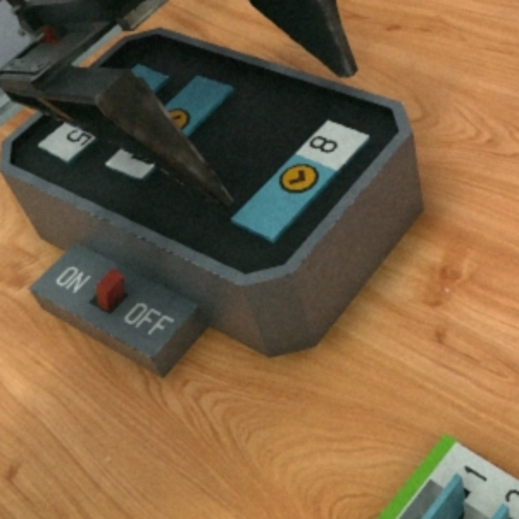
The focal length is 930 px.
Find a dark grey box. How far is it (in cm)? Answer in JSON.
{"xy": [262, 297], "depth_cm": 40.8}
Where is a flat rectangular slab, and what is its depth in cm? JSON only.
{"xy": [321, 156], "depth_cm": 44.9}
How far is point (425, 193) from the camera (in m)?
0.493
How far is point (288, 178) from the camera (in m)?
0.442
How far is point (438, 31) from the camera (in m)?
0.583
